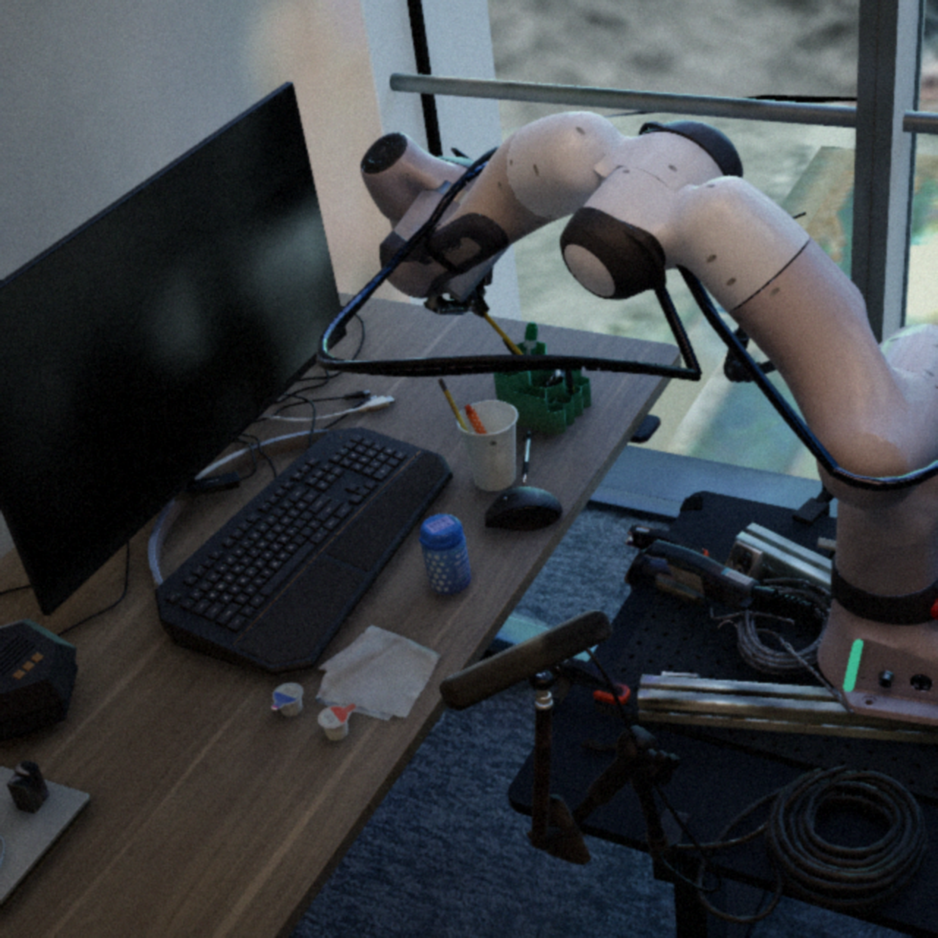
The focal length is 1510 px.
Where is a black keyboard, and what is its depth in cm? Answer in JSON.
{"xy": [296, 585], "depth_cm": 198.8}
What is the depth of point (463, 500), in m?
2.151
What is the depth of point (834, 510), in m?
3.184
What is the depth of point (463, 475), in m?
2.200
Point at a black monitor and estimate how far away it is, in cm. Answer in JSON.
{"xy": [227, 305], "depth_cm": 210.7}
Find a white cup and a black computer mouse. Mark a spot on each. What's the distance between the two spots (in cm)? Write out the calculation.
White cup: at (499, 462), depth ~ 212.5 cm
Black computer mouse: at (526, 503), depth ~ 206.2 cm
Difference across the image ~ 6.7 cm
Depth difference = 212.5 - 206.2 = 6.3 cm
Total distance = sqrt(difference across the image**2 + depth difference**2) = sqrt(6.7**2 + 6.3**2) = 9.2 cm
